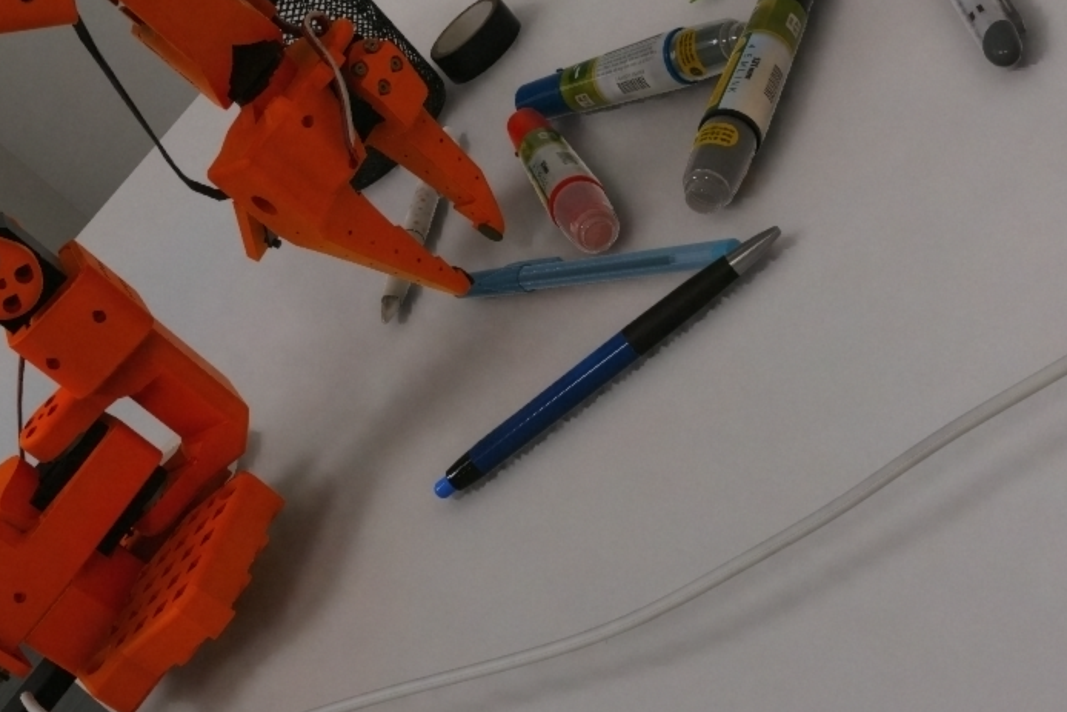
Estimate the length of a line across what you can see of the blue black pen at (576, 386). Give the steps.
Physical size ≈ 13.7 cm
Edge pixels: (437, 495), (779, 227)
Size in the image = √((779 - 437)² + (495 - 227)²) = 434 px
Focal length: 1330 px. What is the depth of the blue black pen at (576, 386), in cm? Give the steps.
Depth = focal length × physical size / size in the image = 1330 × 13.7 / 434 = 42.0 cm
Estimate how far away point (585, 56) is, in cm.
61.1
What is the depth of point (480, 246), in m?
0.549
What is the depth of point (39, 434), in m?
0.438
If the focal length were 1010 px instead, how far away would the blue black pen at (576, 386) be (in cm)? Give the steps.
Depth = focal length × physical size / size in the image = 1010 × 13.7 / 434 = 31.9 cm
